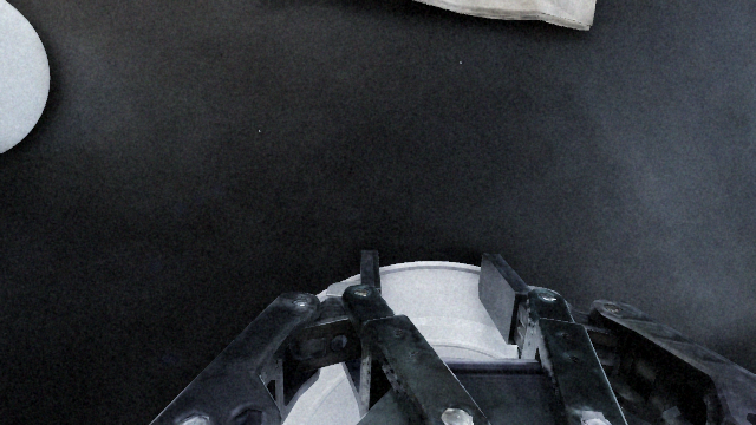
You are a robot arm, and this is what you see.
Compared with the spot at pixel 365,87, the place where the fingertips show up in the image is lower.
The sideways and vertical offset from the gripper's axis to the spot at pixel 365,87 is 2.7 cm to the left and 7.8 cm up.
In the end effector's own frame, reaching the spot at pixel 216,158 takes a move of 9.4 cm to the left, 4.8 cm up and 1.7 cm forward.
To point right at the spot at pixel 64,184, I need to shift 16.0 cm to the left and 3.8 cm up.
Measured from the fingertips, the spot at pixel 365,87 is 8.7 cm away.
